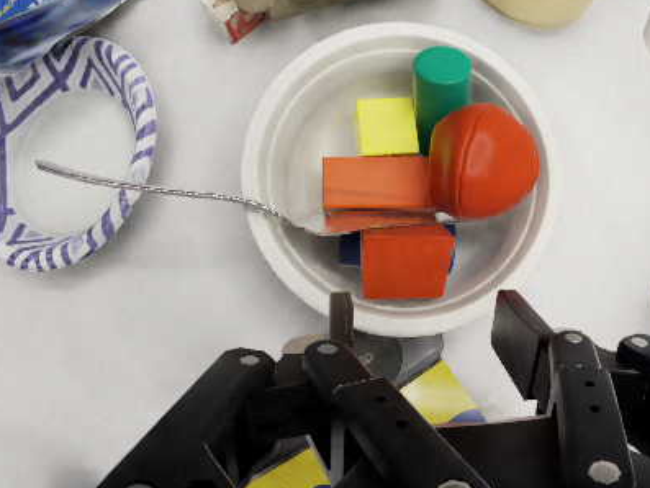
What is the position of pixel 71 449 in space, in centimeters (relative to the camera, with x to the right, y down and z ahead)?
(-16.5, 13.7, 27.8)

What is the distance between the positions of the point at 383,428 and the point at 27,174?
31.9 cm

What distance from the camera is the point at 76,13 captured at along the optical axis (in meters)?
0.235

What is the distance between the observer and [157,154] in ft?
0.976

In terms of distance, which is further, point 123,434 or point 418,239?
point 123,434

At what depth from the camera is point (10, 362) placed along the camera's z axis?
28.7 centimetres

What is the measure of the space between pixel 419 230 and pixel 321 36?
0.156 m

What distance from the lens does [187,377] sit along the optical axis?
0.279m

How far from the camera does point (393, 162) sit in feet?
0.831

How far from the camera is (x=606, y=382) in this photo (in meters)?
0.089

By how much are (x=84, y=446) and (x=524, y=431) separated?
28.7 cm

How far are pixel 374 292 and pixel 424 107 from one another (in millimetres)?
94

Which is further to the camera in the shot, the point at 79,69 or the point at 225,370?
the point at 79,69

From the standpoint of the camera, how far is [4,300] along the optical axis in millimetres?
293

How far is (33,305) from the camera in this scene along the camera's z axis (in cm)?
29.1

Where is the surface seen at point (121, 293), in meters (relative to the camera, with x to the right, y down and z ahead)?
(-0.125, 0.032, 0.288)

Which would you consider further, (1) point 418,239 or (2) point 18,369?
(2) point 18,369

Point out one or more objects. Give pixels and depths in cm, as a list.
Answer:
- red block (405, 264): 21.6 cm
- red toy (480, 158): 20.4 cm
